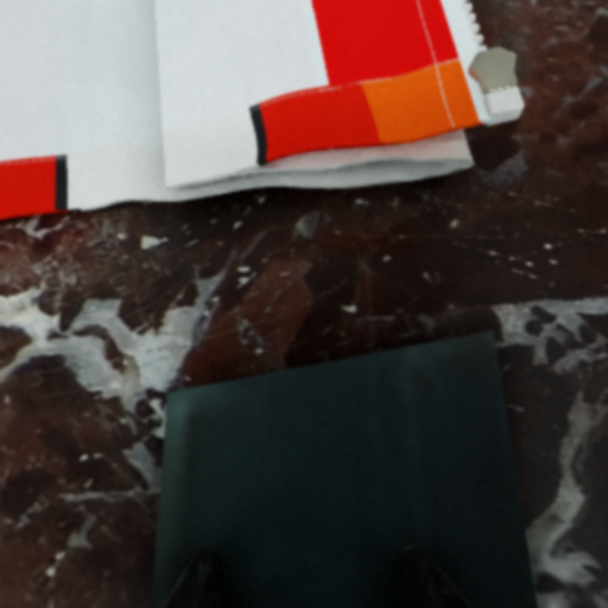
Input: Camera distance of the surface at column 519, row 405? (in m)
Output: 0.111 m
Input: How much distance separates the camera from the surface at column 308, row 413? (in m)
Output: 0.104 m
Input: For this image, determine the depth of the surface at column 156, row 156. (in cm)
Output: 12.7 cm
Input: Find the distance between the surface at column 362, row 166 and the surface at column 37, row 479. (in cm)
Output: 13.2 cm
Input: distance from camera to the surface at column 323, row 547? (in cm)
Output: 9.1 cm
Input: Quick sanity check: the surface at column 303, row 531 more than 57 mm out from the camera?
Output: yes
